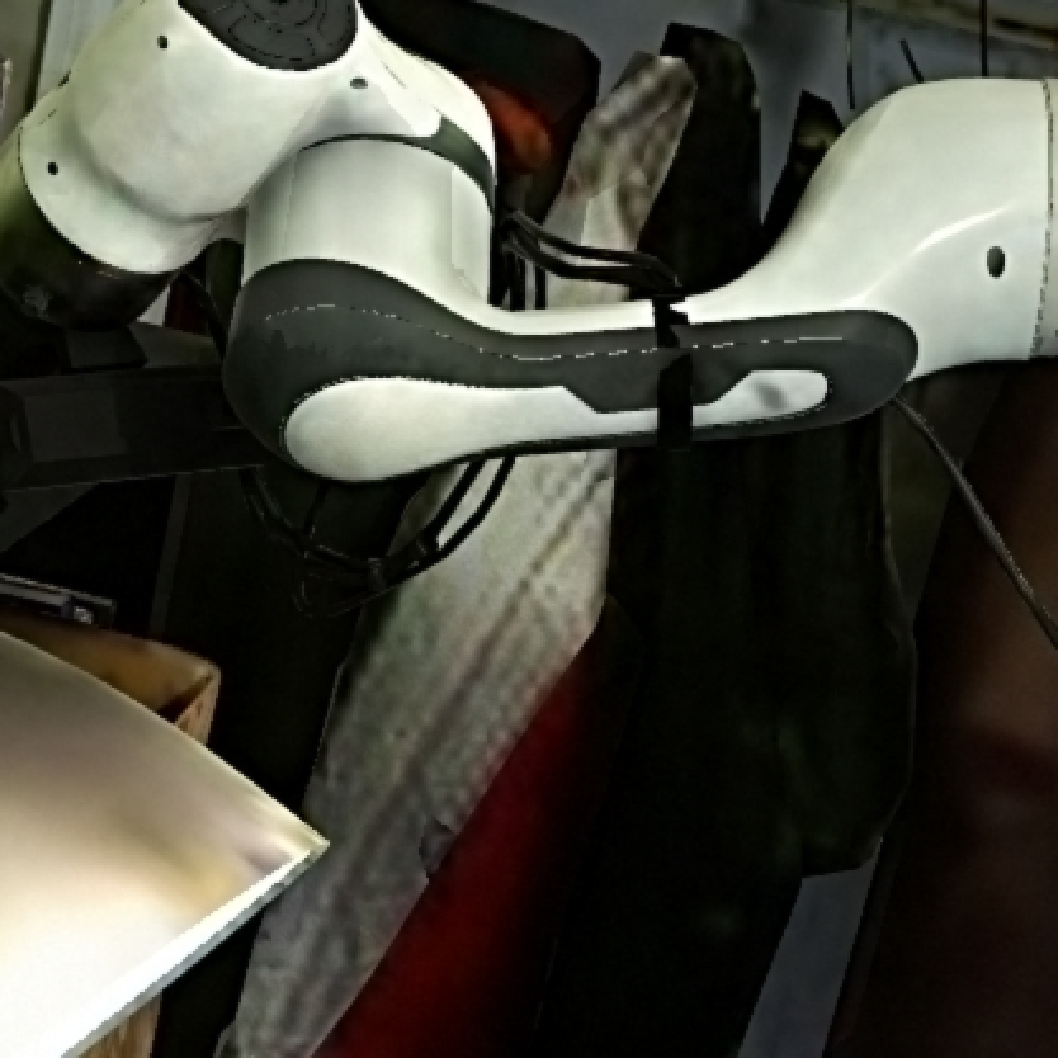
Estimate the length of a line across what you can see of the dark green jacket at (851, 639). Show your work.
Real size: about 9.7 cm
Edges: (756, 651), (913, 632)
Size in the image = sqrt((913 - 756)^2 + (651 - 632)^2) = 158 px
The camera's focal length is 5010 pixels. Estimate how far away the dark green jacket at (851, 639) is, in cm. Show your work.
Depth = focal length * real size / size in the image = 5010 * 9.7 / 158 = 307.6 cm
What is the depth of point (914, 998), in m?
3.20
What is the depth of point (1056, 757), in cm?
311.9
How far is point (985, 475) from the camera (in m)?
3.09
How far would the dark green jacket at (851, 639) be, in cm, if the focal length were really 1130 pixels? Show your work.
Depth = focal length * real size / size in the image = 1130 * 9.7 / 158 = 69.4 cm
